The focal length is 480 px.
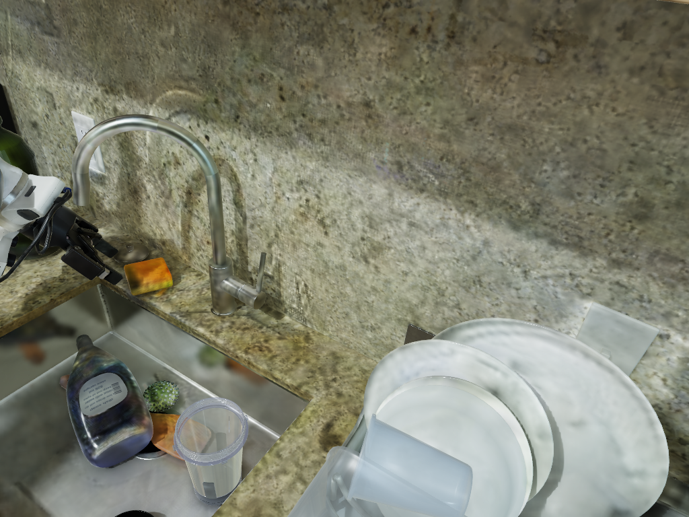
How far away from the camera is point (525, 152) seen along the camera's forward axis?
0.526 meters

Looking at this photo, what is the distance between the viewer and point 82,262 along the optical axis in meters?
0.768

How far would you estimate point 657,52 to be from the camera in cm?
42.6

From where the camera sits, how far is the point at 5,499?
2.393 feet

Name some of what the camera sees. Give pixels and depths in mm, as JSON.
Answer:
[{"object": "orange sponge", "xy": [140, 281], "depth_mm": 897}, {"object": "white plate", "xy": [496, 404], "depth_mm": 510}, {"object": "green spiky ball", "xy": [163, 400], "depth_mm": 863}, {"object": "clear plastic cup", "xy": [207, 424], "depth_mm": 748}, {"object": "translucent plastic cup", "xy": [414, 478], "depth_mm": 378}, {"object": "bottle", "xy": [98, 375], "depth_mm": 852}]

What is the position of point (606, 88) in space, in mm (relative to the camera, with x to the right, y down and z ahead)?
(253, -164, 459)

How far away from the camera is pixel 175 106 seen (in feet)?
2.601

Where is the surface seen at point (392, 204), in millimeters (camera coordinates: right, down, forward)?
(66, -74, 651)

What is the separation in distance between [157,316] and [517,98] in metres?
0.715

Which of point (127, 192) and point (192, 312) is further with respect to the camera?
point (127, 192)

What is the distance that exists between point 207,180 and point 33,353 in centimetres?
49.4

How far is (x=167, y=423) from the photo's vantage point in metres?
0.850

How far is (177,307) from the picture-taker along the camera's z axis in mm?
886

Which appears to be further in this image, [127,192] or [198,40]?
[127,192]

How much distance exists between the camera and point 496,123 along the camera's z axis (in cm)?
52.9

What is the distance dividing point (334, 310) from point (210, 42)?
457 mm

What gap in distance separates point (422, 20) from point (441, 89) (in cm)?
7.5

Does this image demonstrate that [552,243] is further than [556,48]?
Yes
